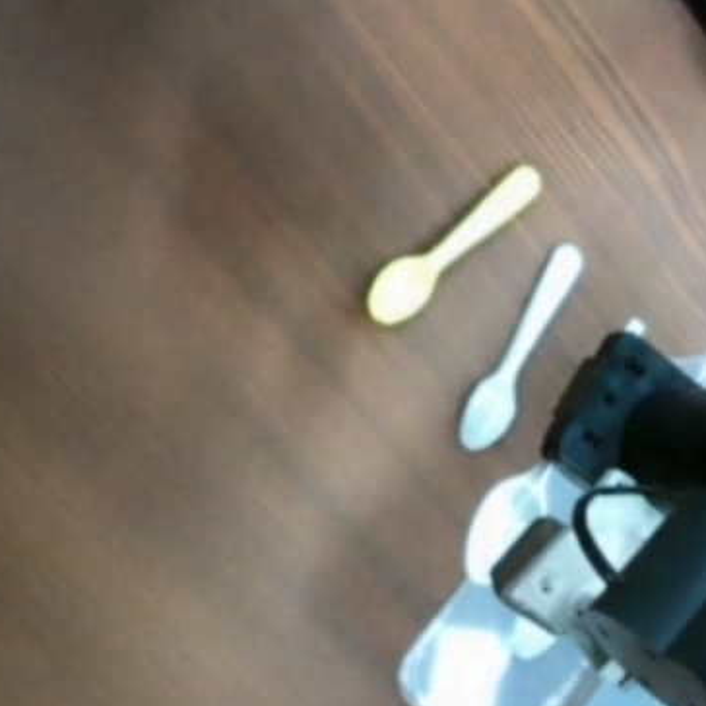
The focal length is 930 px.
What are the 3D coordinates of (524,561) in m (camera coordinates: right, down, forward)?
(0.075, 0.090, 0.400)

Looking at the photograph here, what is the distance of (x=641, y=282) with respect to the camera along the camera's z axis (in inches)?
26.35

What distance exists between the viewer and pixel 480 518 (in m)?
0.487

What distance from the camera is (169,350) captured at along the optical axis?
0.552m

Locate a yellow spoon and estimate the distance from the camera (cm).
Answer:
[390, 291], 59.6 cm

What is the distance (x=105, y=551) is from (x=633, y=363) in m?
0.315

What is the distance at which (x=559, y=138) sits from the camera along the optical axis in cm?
64.7

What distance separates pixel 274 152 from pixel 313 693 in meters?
0.334

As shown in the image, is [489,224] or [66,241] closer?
[66,241]

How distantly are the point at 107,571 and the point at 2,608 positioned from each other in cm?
5.6

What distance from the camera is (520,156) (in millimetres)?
636

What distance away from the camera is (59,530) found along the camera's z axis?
1.737 feet

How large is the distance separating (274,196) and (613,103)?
0.267 metres

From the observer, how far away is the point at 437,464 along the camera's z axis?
2.002 feet

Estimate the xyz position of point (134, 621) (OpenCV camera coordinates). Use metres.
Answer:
(-0.124, 0.153, 0.543)

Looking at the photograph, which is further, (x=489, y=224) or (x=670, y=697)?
(x=489, y=224)

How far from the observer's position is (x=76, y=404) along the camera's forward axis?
533 mm
